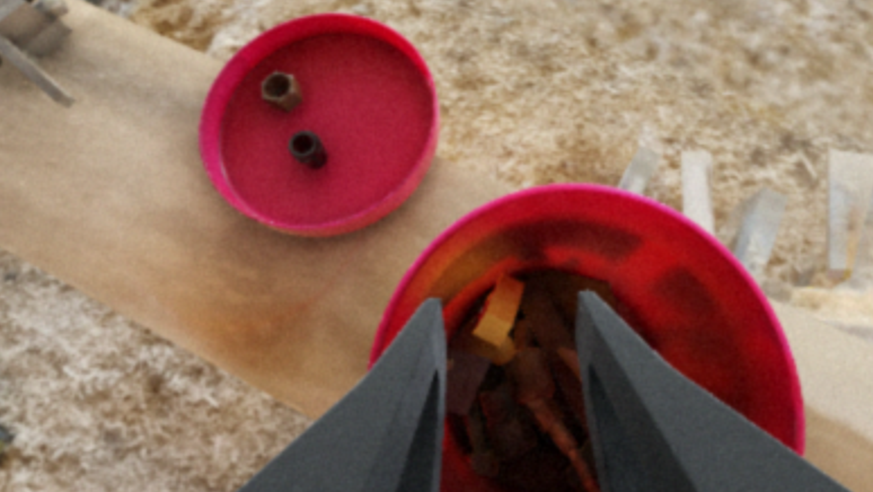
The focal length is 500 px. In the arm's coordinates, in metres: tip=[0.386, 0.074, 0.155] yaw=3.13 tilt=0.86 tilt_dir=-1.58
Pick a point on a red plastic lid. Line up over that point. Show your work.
Red plastic lid: pixel (353, 80)
Where the gripper would land: (509, 337)
Error right in the image ~ -0.077 m
Error up in the image ~ 0.140 m
Image right, in the arm's axes = (cos(yaw), sin(yaw)) = (cos(3.13), sin(3.13)) = (-1.000, 0.012)
Image up, in the arm's axes = (-sin(yaw), cos(yaw)) = (-0.012, -1.000)
Move = error right * image right + error up * image up = -0.077 * (-1.000, 0.012) + 0.140 * (-0.012, -1.000) = (0.075, -0.141) m
New position = tip + move = (0.386, 0.074) + (0.075, -0.141) = (0.461, -0.067) m
Length of the move = sqrt(0.075**2 + (-0.141)**2) = 0.160 m
Lined up before the move (within 0.02 m)? 0.160 >= 0.02, so no
